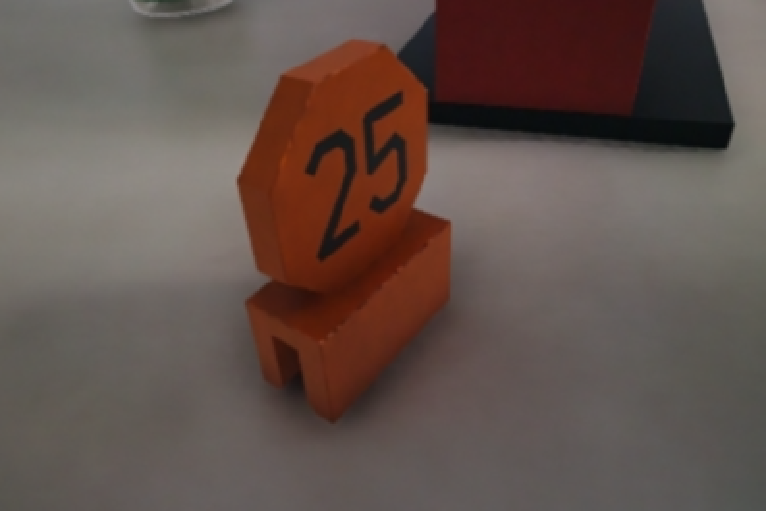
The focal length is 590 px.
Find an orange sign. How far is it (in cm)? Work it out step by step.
Position in the image: (352, 203)
Opposite edges: (334, 48), (356, 398)
Span in pixels = √((356 − 334)² + (398 − 48)²) = 351 px
Real span ≈ 6.1 cm
Depth = focal length × real span / span in pixels = 590 × 6.1 / 351 = 10.3 cm
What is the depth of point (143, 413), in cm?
11.2
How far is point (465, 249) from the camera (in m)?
0.142
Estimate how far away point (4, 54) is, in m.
0.317
